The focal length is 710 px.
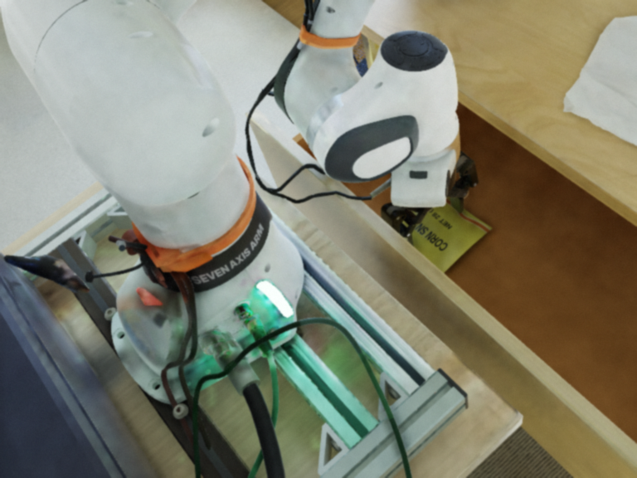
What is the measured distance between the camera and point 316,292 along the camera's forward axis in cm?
77.9

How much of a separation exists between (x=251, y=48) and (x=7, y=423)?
1.68 meters

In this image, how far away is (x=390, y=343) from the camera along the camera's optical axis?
730mm

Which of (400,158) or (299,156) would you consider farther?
(299,156)

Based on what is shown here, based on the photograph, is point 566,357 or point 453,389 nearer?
point 453,389

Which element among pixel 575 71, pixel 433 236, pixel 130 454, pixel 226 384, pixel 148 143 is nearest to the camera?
pixel 148 143

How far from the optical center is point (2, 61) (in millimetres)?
2335

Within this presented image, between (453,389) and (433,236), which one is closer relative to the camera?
(453,389)

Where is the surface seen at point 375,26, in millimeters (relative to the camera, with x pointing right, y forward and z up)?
(78, 980, 291)

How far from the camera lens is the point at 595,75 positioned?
2.815ft

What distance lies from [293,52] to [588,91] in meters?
0.35

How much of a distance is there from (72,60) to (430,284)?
491 mm

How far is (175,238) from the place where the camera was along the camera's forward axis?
2.023ft

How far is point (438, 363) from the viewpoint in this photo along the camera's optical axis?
74.9 cm

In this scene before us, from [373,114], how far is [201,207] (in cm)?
24.9

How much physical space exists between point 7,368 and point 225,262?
0.700 ft

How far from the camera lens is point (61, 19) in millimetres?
474

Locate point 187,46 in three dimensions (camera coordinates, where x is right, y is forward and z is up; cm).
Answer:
(-8.6, 46.9, 12.7)

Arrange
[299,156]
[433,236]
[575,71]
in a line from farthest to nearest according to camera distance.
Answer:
[433,236], [299,156], [575,71]

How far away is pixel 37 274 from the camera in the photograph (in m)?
0.81

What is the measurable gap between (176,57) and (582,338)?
681 mm

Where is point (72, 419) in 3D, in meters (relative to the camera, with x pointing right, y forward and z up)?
(-0.207, 0.601, -0.152)

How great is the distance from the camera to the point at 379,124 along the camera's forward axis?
2.468 ft
